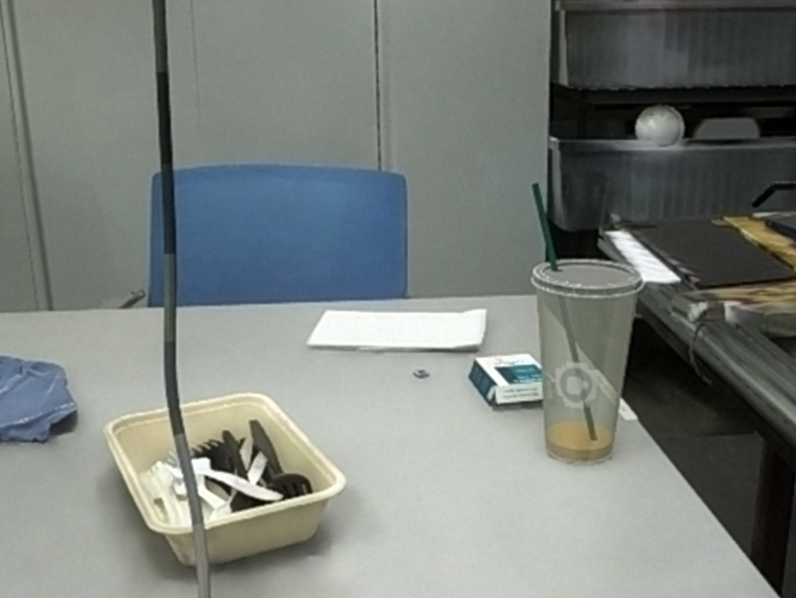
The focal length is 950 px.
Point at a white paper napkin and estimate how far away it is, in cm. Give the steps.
Pixel: (463, 325)
Edge pixels: (314, 331), (484, 331)
Span in pixels = 484 − 314 = 170 px
Real span ≈ 21.5 cm
Depth = focal length × real span ÷ span in pixels = 950 × 21.5 ÷ 170 = 120.1 cm
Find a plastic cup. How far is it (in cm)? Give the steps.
Pixel: (586, 420)
Edge pixels: (542, 374), (623, 378)
Span in pixels = √((623 − 542)² + (378 − 374)²) = 81 px
Real span ≈ 7.1 cm
Depth = focal length × real span ÷ span in pixels = 950 × 7.1 ÷ 81 = 83.3 cm
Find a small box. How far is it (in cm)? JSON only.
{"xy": [525, 381], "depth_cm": 99.9}
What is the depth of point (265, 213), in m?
1.611
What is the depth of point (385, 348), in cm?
115.9
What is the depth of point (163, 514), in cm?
78.4
